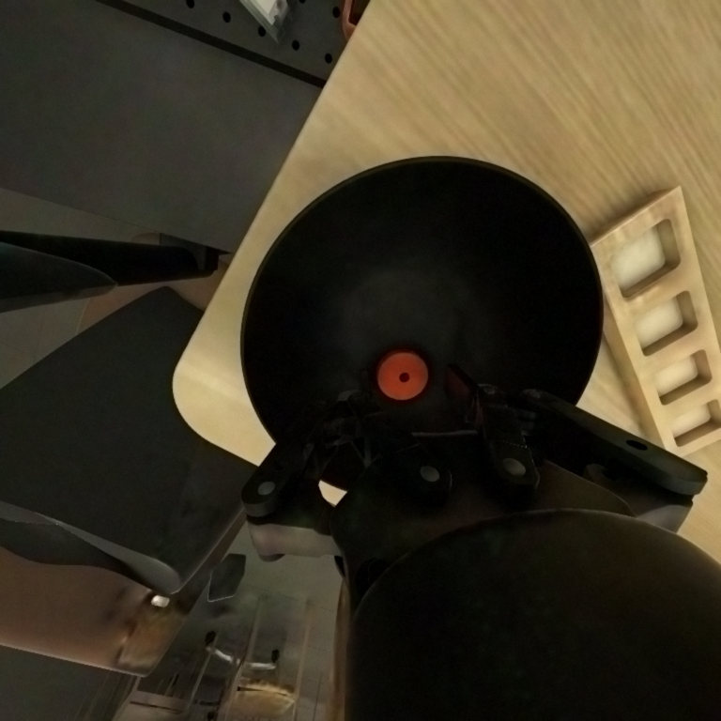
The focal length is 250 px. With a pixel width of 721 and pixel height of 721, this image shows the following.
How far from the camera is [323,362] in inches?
7.01

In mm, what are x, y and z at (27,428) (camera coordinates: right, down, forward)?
(-405, 83, 302)

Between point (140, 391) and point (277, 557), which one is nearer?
point (277, 557)

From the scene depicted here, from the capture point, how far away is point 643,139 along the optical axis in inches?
5.60

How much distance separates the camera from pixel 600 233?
15.3 cm

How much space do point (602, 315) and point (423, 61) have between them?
6.08 inches

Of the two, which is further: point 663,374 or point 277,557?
point 663,374

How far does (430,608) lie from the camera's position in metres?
0.035

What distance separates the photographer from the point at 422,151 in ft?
0.465

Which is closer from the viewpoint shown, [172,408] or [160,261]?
[160,261]

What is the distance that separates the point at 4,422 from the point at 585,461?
1.795ft

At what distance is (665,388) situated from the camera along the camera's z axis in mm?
197

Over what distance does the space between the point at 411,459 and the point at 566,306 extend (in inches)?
4.52

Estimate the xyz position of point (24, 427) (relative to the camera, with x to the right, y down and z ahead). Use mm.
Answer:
(-407, 81, 302)

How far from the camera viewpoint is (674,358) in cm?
17.8

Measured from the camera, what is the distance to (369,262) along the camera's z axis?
15.6cm

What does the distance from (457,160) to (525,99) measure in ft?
0.326

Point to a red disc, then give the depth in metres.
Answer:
(400, 389), 0.179 metres
